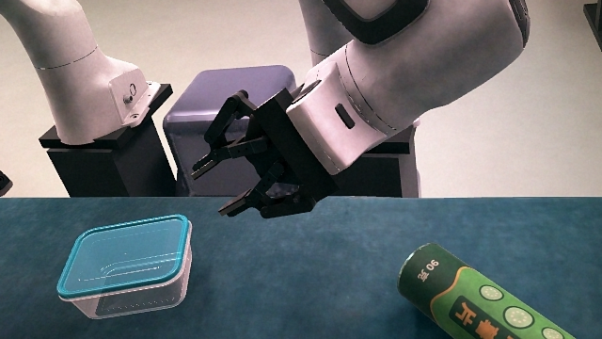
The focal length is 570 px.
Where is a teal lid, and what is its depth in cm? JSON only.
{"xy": [129, 268], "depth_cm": 63.0}
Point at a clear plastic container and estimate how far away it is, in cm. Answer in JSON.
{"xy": [129, 297], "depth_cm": 62.2}
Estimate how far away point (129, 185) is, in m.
1.034
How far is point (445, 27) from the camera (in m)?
0.407
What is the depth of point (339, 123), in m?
0.437
